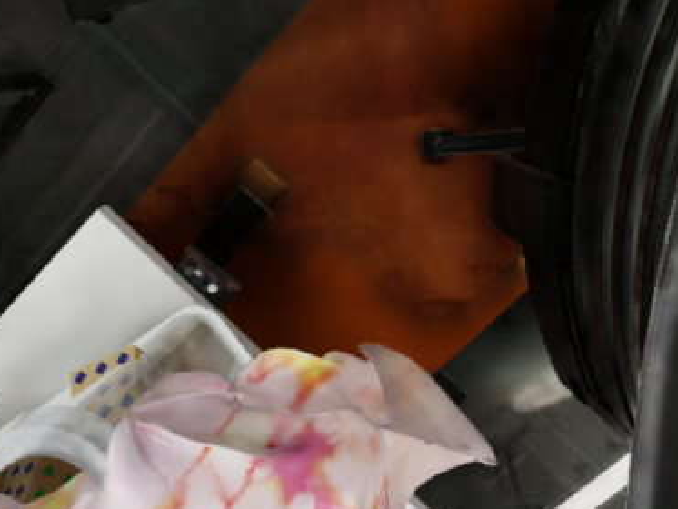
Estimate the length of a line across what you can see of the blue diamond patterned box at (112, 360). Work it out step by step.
Real span ≈ 5.4 cm
Opposite edges: (70, 386), (136, 347)
Apparent span = √((136 - 70)² + (386 - 347)²) = 77 px
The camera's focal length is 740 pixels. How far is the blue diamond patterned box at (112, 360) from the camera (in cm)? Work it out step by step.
Distance from the camera = focal length · real span / apparent span = 740 · 5.4 / 77 = 51.9 cm
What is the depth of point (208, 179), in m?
1.305
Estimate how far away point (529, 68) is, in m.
1.204
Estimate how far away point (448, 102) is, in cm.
123.1
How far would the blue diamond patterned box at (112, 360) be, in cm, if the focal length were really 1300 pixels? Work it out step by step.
Distance from the camera = focal length · real span / apparent span = 1300 · 5.4 / 77 = 91.2 cm
